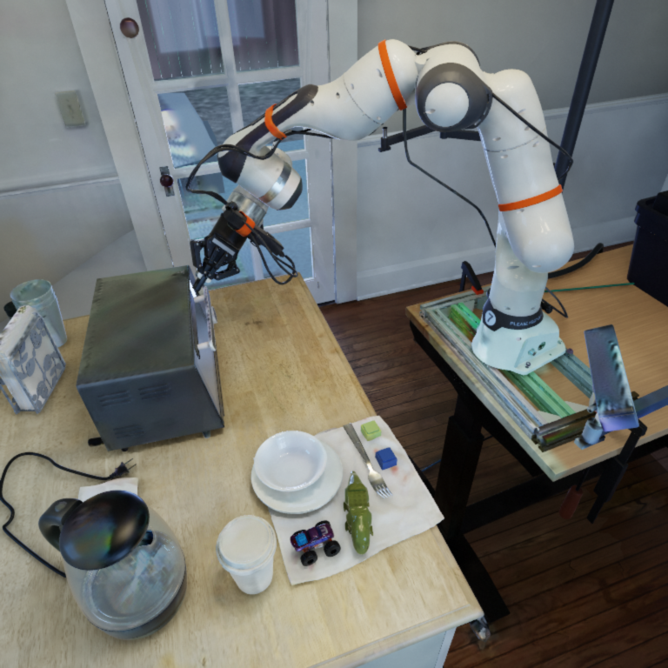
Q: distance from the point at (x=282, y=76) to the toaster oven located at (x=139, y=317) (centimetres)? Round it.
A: 151 cm
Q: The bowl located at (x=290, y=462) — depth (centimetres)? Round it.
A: 101 cm
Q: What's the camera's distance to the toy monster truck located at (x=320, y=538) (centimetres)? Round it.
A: 85 cm
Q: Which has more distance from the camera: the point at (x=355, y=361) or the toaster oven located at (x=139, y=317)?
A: the point at (x=355, y=361)
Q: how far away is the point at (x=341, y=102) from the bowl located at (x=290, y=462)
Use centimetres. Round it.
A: 67 cm
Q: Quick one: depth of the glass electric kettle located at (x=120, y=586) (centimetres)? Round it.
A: 69 cm
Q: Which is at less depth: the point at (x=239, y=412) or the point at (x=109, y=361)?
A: the point at (x=109, y=361)
